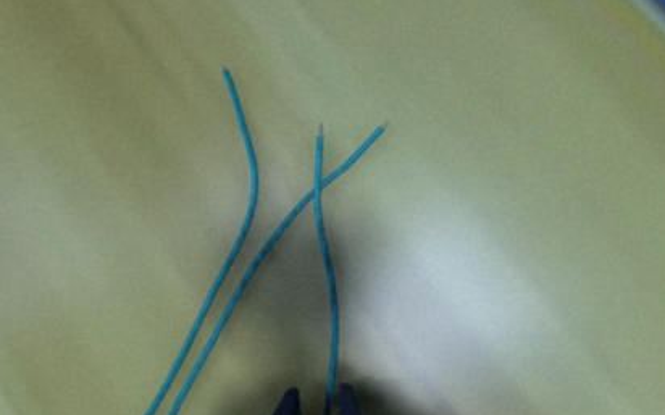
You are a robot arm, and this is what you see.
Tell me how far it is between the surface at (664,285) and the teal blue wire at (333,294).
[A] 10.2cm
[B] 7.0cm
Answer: [A] 10.2cm
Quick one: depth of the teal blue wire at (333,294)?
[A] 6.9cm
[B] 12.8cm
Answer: [B] 12.8cm
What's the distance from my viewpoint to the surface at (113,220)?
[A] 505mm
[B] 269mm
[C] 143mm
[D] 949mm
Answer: [C] 143mm
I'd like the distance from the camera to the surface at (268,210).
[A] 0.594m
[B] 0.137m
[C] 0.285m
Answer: [B] 0.137m
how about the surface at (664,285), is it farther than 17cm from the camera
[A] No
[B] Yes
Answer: [A] No
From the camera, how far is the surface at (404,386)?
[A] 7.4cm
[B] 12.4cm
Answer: [B] 12.4cm
